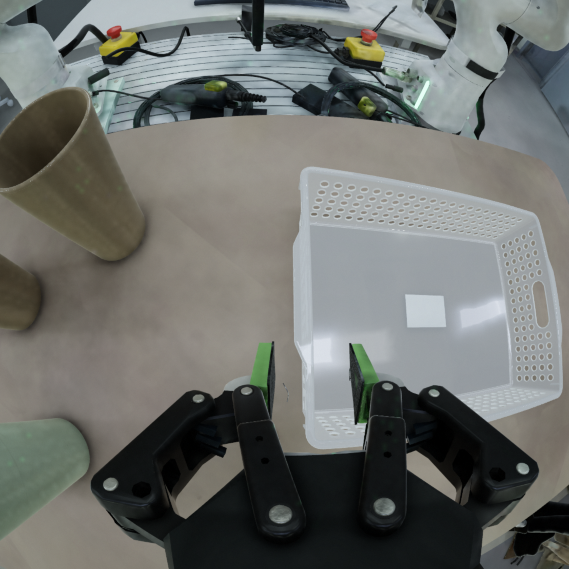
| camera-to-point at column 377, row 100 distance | 500 mm |
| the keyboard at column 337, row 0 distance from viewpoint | 572 mm |
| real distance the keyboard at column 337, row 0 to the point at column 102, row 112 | 710 mm |
